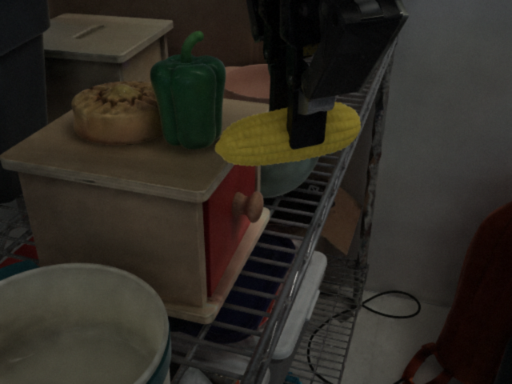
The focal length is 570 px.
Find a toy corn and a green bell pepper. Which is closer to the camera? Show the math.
Toy corn: pixel (264, 130), depth ≈ 31.5 cm
Green bell pepper: pixel (186, 76), depth ≈ 35.5 cm
Depths: 31.5 < 35.5
Closer: toy corn
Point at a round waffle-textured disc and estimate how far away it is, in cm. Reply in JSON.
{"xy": [95, 113], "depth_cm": 38.4}
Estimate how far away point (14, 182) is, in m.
0.523
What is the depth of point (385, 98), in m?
1.157
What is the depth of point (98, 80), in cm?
59.9
